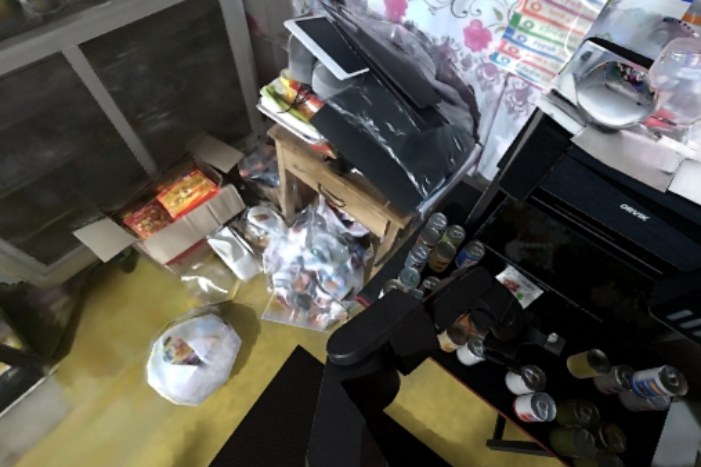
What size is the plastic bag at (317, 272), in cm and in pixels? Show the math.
Real size ≈ 46.3 cm
Endpoints: (272, 321), (347, 241)
Size in the image = √((347 - 272)² + (321 - 241)²) = 110 px
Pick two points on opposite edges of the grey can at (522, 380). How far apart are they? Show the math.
Real size ≈ 8.9 cm
Endpoints: (506, 383), (544, 376)
Size in the image = √((544 - 506)² + (383 - 376)²) = 39 px
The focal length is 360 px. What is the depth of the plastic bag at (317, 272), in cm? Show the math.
Distance = focal length · real size / size in the image = 360 · 46.3 / 110 = 151.5 cm
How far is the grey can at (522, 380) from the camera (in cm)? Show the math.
Distance = focal length · real size / size in the image = 360 · 8.9 / 39 = 82.2 cm
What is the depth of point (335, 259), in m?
1.524
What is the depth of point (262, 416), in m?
1.394
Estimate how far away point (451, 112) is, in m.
1.028
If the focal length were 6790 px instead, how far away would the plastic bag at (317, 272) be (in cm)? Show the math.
Distance = focal length · real size / size in the image = 6790 · 46.3 / 110 = 2858.0 cm
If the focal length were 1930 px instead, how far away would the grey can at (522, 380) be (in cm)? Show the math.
Distance = focal length · real size / size in the image = 1930 · 8.9 / 39 = 440.4 cm
